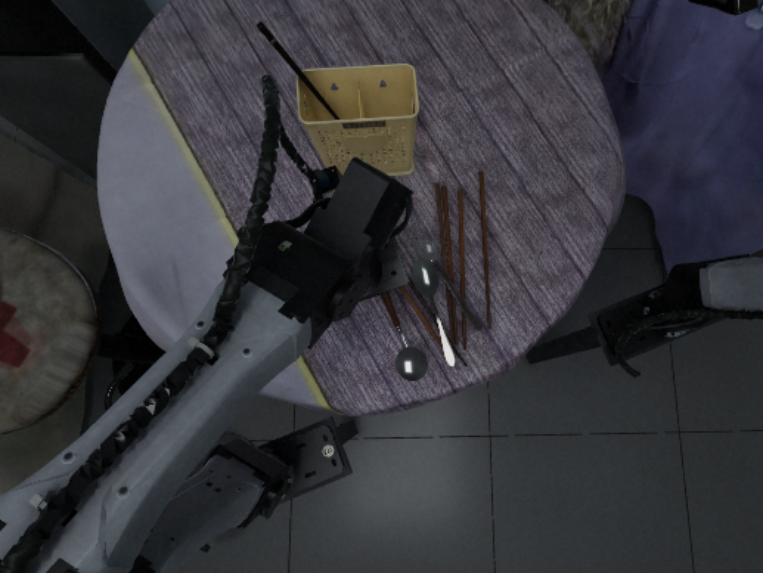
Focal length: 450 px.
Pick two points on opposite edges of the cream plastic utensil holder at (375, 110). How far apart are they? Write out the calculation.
Physical span ≈ 14.2 cm
Edge pixels: (299, 119), (415, 119)
Apparent span = 415 - 299 = 116 px
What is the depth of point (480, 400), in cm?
142.0
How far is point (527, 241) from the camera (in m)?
0.703
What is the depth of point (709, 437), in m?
1.430
